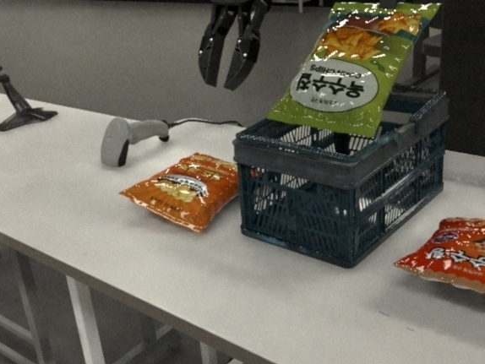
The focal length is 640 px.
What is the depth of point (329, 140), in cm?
111.7
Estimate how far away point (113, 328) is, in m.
2.074
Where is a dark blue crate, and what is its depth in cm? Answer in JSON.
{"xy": [352, 188], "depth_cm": 81.2}
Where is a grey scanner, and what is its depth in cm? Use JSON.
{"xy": [114, 142], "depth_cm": 127.8}
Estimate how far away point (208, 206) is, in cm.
101.9
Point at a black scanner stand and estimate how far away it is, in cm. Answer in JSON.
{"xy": [41, 116], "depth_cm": 177.1}
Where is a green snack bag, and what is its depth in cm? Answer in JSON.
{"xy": [342, 73], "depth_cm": 87.9}
